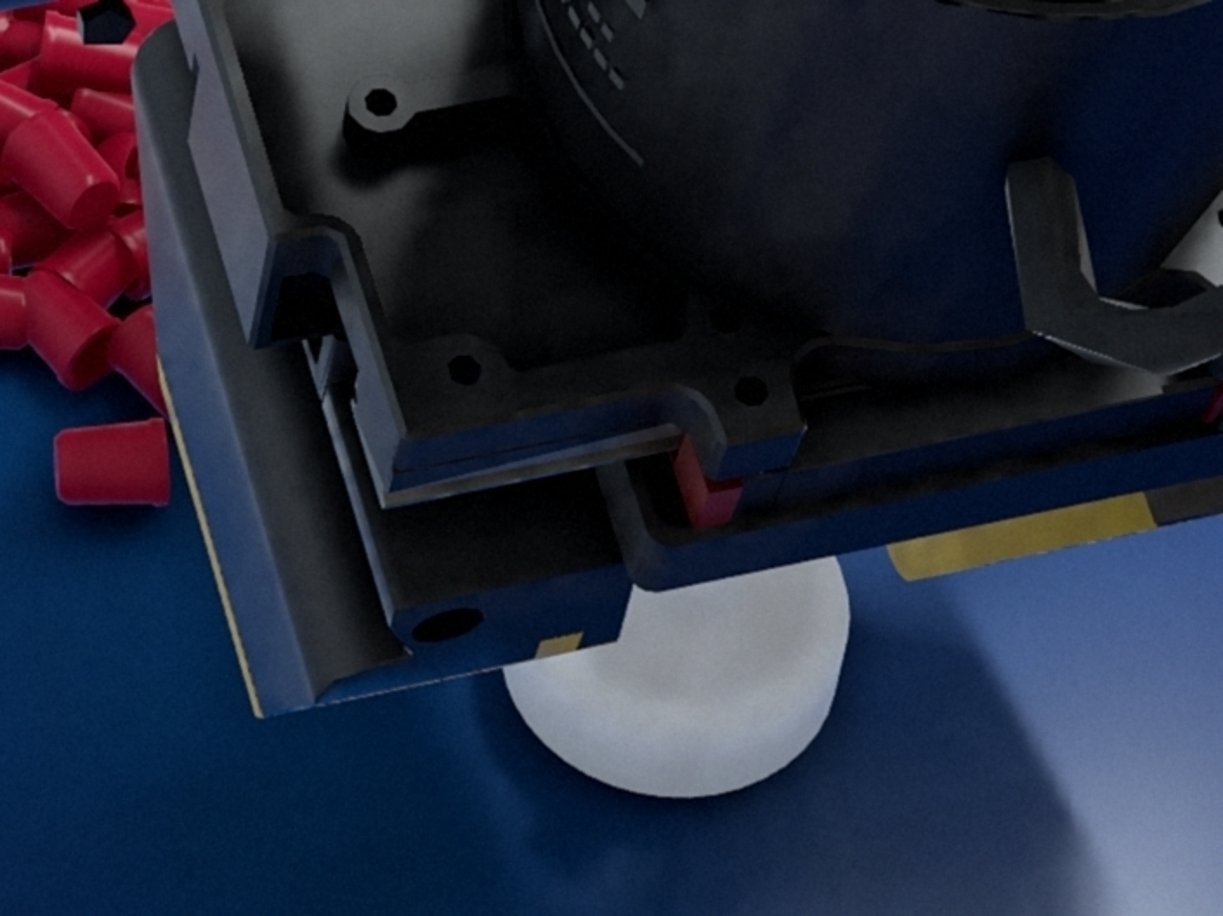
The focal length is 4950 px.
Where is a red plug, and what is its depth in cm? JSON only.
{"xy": [118, 471], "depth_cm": 47.4}
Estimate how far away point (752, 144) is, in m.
0.343
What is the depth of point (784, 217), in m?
0.349
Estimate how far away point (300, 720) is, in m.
0.467
